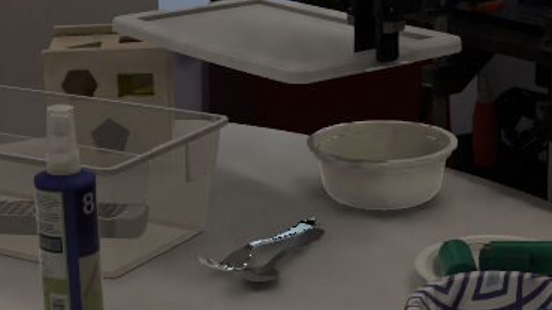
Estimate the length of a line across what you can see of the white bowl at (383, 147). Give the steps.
Actual size ≈ 12.8 cm
Edges: (318, 164), (445, 164)
Apparent size = 445 - 318 = 127 px
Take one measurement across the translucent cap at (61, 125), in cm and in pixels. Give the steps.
Actual size ≈ 3.8 cm
Edges: (61, 105), (61, 152)
Apparent size = 152 - 105 = 47 px
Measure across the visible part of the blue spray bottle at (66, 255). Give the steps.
Actual size ≈ 5.1 cm
Edges: (38, 258), (101, 253)
Apparent size = √((101 - 38)² + (258 - 253)²) = 63 px
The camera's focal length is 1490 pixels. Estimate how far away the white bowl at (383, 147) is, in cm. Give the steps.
Depth = focal length · actual size / apparent size = 1490 · 12.8 / 127 = 150.2 cm
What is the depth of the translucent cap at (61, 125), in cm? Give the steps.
Depth = focal length · actual size / apparent size = 1490 · 3.8 / 47 = 120.5 cm
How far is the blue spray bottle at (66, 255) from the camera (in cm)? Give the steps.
Depth = focal length · actual size / apparent size = 1490 · 5.1 / 63 = 120.6 cm
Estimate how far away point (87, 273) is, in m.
1.212
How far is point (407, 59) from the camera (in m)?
1.357
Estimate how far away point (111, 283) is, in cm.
135.1
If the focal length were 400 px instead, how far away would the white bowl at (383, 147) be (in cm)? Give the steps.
Depth = focal length · actual size / apparent size = 400 · 12.8 / 127 = 40.3 cm
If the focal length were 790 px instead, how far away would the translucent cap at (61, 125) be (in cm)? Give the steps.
Depth = focal length · actual size / apparent size = 790 · 3.8 / 47 = 63.9 cm
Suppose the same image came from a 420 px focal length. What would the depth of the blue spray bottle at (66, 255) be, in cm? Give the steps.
Depth = focal length · actual size / apparent size = 420 · 5.1 / 63 = 34.0 cm
